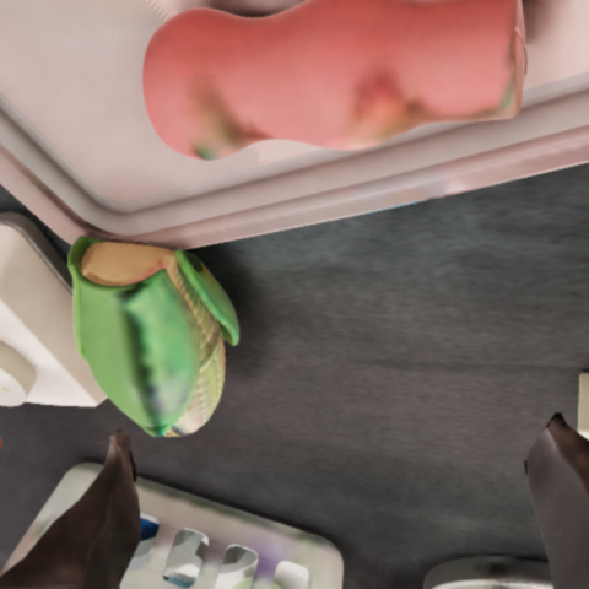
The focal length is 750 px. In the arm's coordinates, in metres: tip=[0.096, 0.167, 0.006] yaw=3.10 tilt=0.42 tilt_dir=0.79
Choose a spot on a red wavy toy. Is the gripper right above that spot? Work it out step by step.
Red wavy toy: at (390, 44)
Going straight down, the gripper lands at: (416, 120)
Gap right in the picture: about -0.007 m
Gap up in the picture: about 0.030 m
Picture right, in the arm's axes = (cos(yaw), sin(yaw)) = (cos(3.10), sin(3.10)) = (-0.999, 0.042)
Picture up, in the arm's axes = (-sin(yaw), cos(yaw)) = (-0.042, -0.999)
Move = gap right * picture right + gap up * picture up = -0.007 * (-0.999, 0.042) + 0.030 * (-0.042, -0.999) = (0.006, -0.030) m
New position = tip + move = (0.096, 0.167) + (0.006, -0.030) = (0.102, 0.137) m
Distance to move = sqrt(0.006^2 + (-0.030)^2) = 0.031 m
Lined up (within 0.02 m)? 0.031 >= 0.02, so no
